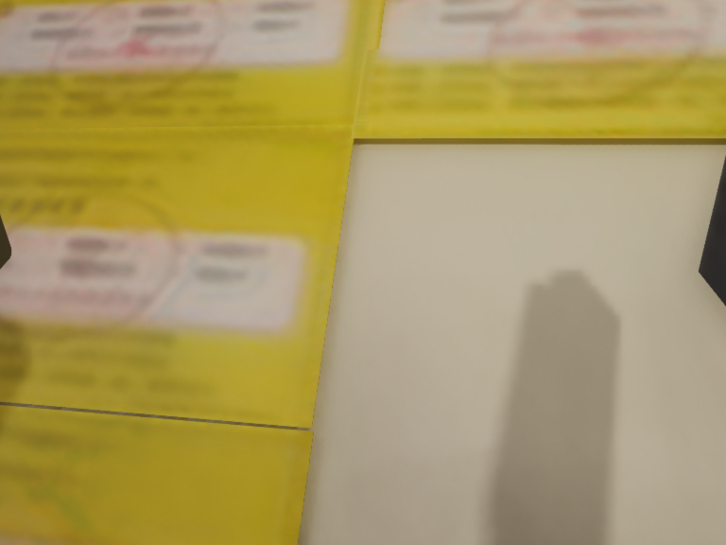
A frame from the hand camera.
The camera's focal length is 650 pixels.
In this image, the depth of point <118, 48> is roughly 13.9 cm.
Point <211, 399> is at a depth of 10.5 cm.
Weighing point <575, 22> against point <297, 517> for camera distance, the nearer is point <297, 517>.
Measured from the camera, point <282, 111> is 12.5 cm away.
